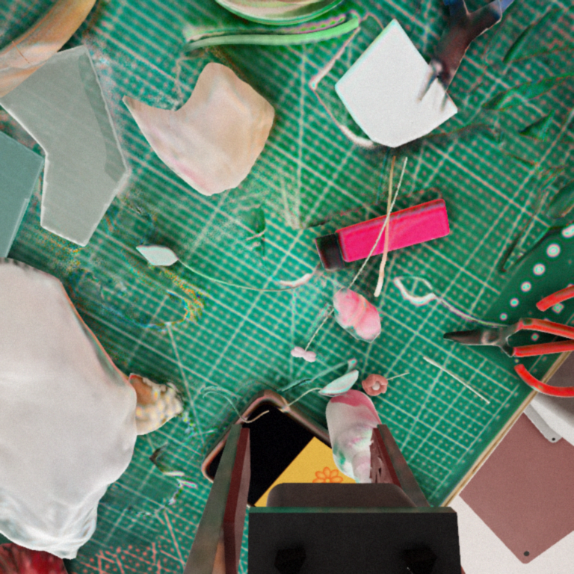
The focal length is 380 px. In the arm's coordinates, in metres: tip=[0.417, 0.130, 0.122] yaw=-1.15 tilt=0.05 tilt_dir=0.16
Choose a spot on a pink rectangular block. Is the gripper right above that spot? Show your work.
Pink rectangular block: pixel (436, 223)
Going straight down, the gripper lands at: (297, 354)
Gap right in the picture ≈ 0.082 m
Gap up in the picture ≈ 0.085 m
Picture right, in the arm's axes = (cos(yaw), sin(yaw)) = (cos(-1.15), sin(-1.15)) = (0.408, -0.913)
Picture up, in the arm's axes = (-sin(yaw), cos(yaw)) = (0.913, 0.408)
Move = gap right * picture right + gap up * picture up = 0.082 * (0.408, -0.913) + 0.085 * (0.913, 0.408) = (0.111, -0.040) m
Goal = tip + move = (0.417, 0.130) + (0.111, -0.040) = (0.528, 0.090) m
Length of the move = sqrt(0.111^2 + (-0.040)^2) = 0.118 m
Lined up (within 0.02 m)? 0.118 >= 0.02, so no
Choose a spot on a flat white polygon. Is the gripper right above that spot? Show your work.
Flat white polygon: pixel (372, 100)
Going straight down, the gripper lands at: (297, 354)
Gap right in the picture ≈ 0.043 m
Gap up in the picture ≈ 0.155 m
Picture right, in the arm's axes = (cos(yaw), sin(yaw)) = (cos(-1.15), sin(-1.15)) = (0.408, -0.913)
Picture up, in the arm's axes = (-sin(yaw), cos(yaw)) = (0.913, 0.408)
Move = gap right * picture right + gap up * picture up = 0.043 * (0.408, -0.913) + 0.155 * (0.913, 0.408) = (0.159, 0.024) m
Goal = tip + move = (0.417, 0.130) + (0.159, 0.024) = (0.576, 0.154) m
Length of the move = sqrt(0.159^2 + 0.024^2) = 0.161 m
Lined up (within 0.02 m)? 0.161 >= 0.02, so no
